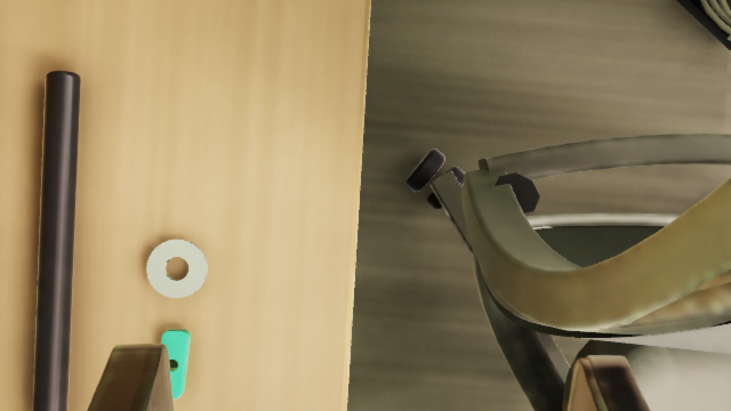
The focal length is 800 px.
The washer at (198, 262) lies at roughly 269 millimeters from the camera.
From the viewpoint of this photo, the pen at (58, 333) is 261 millimeters away.
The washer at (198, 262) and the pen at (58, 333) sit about 50 millimeters from each other.
